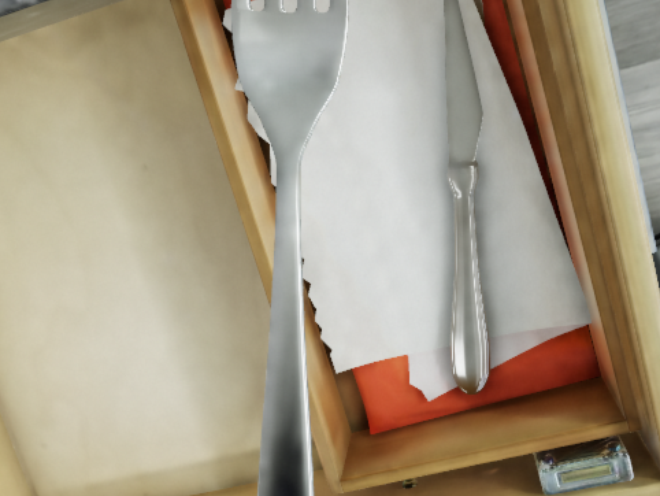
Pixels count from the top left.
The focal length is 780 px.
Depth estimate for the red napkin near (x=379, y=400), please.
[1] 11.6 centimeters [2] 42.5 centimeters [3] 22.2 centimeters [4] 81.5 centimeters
2
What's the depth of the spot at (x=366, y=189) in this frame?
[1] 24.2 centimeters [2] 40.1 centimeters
2
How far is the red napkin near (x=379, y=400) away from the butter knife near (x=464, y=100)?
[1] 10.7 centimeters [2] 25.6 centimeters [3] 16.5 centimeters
3
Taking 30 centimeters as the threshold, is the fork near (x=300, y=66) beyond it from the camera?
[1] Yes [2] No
2
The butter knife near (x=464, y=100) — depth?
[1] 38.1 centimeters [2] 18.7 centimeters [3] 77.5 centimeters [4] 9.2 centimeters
1
